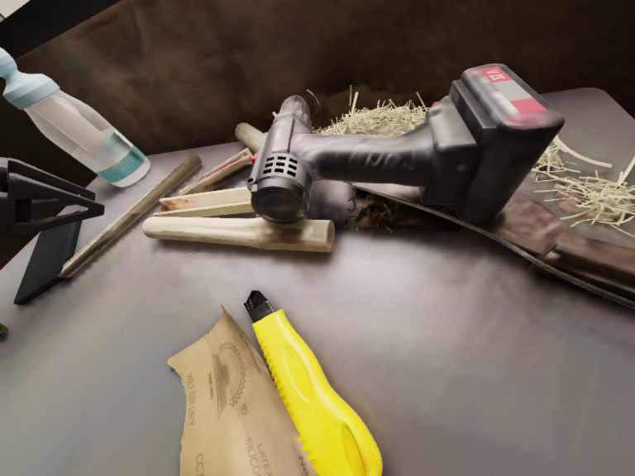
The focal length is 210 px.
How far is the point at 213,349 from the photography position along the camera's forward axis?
0.182 m

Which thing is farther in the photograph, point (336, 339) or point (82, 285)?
point (82, 285)

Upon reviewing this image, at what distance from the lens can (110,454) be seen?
16.4 centimetres

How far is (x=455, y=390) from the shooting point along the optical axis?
0.130 meters

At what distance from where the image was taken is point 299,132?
0.667 feet

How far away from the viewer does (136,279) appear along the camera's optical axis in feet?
0.871

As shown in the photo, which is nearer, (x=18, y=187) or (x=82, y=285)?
(x=18, y=187)

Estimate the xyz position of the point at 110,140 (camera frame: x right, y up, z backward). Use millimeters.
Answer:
(-369, 175, -367)

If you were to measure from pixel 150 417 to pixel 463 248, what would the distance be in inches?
11.75

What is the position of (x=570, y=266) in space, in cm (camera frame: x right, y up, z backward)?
(16.1, -1.8, -13.1)

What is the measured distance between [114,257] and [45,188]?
0.111 m

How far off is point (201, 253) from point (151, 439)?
170 millimetres

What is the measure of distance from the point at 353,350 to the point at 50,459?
0.899ft

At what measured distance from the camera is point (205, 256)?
0.254 metres

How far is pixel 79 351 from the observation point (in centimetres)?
22.8

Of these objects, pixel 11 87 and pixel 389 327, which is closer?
pixel 389 327

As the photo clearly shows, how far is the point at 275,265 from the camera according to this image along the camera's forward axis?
0.219 meters
